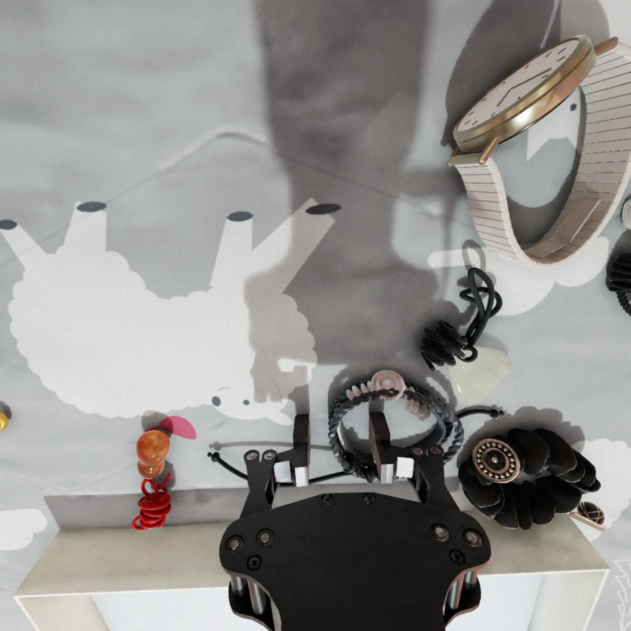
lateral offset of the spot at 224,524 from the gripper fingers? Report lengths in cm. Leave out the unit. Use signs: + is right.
-7.3
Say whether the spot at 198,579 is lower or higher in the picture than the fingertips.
lower
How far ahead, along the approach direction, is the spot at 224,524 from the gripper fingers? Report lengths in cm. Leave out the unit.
0.5
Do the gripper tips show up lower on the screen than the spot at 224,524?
no
